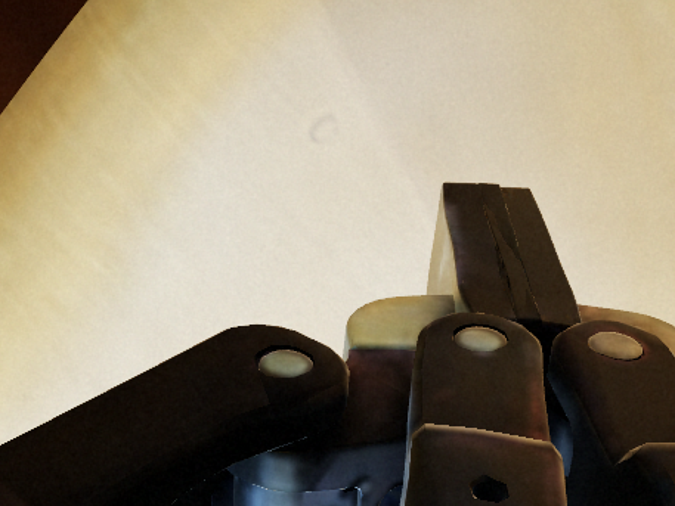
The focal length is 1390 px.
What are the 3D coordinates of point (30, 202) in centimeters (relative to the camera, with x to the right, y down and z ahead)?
(-14.3, -2.3, 64.0)

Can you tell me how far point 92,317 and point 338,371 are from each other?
1.734ft

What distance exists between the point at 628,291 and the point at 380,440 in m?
0.424

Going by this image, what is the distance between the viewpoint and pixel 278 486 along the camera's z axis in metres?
0.121

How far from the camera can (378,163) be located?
1.843 ft

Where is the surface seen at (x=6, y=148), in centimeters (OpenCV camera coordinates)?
(-15.6, -4.9, 64.9)

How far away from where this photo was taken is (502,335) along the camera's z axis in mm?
129

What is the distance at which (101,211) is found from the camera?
620mm

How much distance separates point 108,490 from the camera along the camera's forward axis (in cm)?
10.3

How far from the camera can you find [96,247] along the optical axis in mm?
626

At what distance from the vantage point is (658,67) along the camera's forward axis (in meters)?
0.505

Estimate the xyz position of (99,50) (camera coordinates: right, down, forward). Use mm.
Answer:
(-104, -88, 606)

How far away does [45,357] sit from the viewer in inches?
25.68

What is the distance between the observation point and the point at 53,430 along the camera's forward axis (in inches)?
4.33
